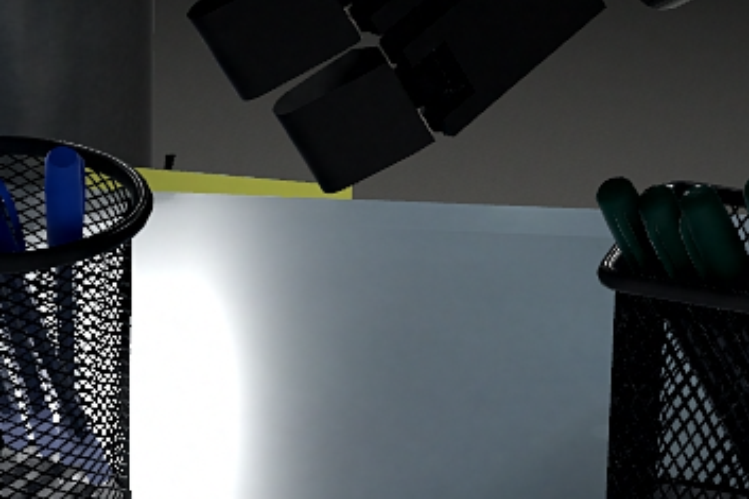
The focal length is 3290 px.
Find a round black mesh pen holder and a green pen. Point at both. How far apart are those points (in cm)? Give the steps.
Round black mesh pen holder: pixel (56, 483), depth ≈ 97.1 cm
Green pen: pixel (697, 207), depth ≈ 87.4 cm
Gap in the image plane ≈ 20.3 cm
Depth gap = 97.1 - 87.4 = 9.7 cm
Distance = √(gap in the image plane² + depth gap²) = √(20.3² + 9.7²) = 22.5 cm
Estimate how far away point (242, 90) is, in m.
0.827
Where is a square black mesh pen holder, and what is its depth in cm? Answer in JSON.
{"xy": [624, 461], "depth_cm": 94.3}
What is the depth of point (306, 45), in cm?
82.2
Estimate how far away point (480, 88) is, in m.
0.842
